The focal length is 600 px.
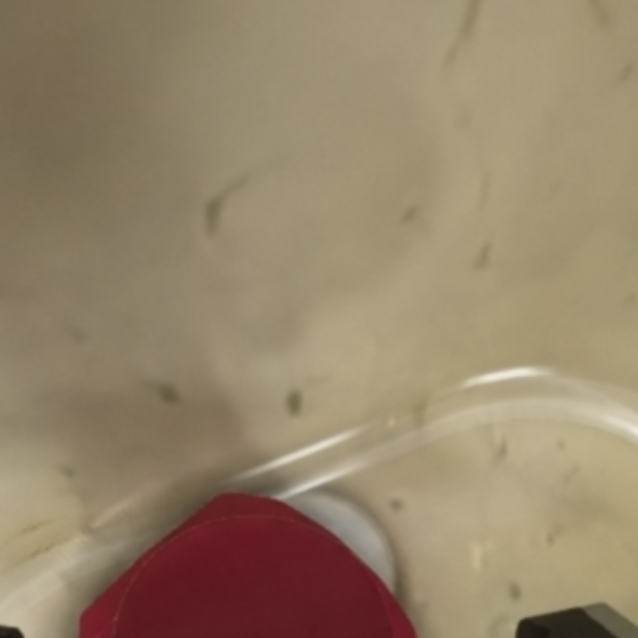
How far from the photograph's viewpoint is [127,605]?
8.8cm

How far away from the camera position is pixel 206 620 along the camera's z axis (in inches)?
3.48

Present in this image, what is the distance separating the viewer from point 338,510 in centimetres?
20.3

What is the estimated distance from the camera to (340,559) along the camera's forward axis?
9.7 centimetres

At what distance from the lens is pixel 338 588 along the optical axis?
94 mm

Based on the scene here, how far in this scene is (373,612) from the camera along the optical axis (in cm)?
9.2

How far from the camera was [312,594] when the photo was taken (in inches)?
3.66

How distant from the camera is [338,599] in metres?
0.093

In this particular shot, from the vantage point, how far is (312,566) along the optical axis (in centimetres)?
9.6
